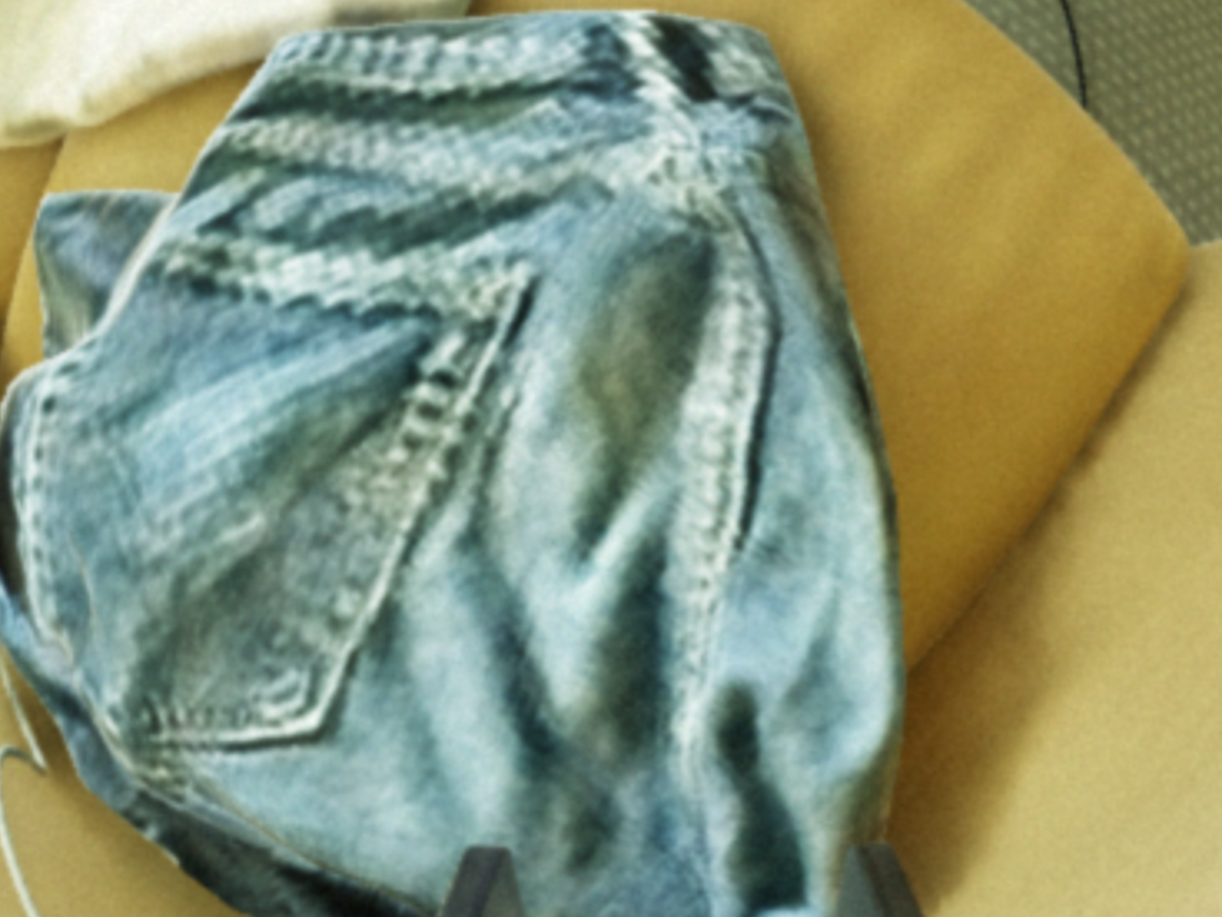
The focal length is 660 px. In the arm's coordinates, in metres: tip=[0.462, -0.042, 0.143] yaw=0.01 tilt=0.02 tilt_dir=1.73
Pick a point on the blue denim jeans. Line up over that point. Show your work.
Blue denim jeans: pixel (483, 576)
Where the gripper would land: (679, 681)
Gap right in the image ≈ -0.051 m
Gap up in the image ≈ 0.025 m
Image right, in the arm's axes = (cos(yaw), sin(yaw)) = (cos(0.01), sin(0.01)) = (1.000, 0.010)
Image up, in the arm's axes = (-sin(yaw), cos(yaw)) = (-0.010, 1.000)
Move = gap right × image right + gap up × image up = -0.051 × (1.000, 0.010) + 0.025 × (-0.010, 1.000) = (-0.051, 0.024) m
Goal = tip + move = (0.462, -0.042) + (-0.051, 0.024) = (0.411, -0.018) m
Distance to move = √((-0.051)² + 0.024²) = 0.056 m
Lined up already (within 0.02 m)? 0.056 ≥ 0.02, so no
